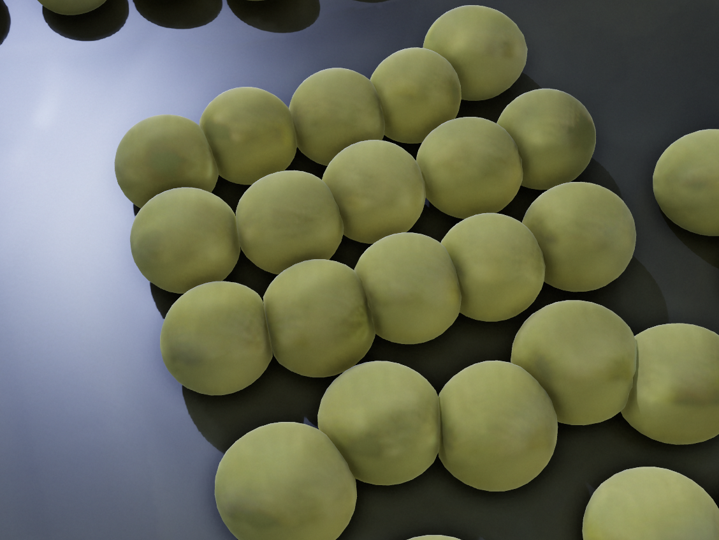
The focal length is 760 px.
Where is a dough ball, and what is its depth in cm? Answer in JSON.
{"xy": [684, 404], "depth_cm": 18.3}
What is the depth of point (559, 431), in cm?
20.2
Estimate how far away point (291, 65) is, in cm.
27.9
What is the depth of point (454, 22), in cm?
25.3
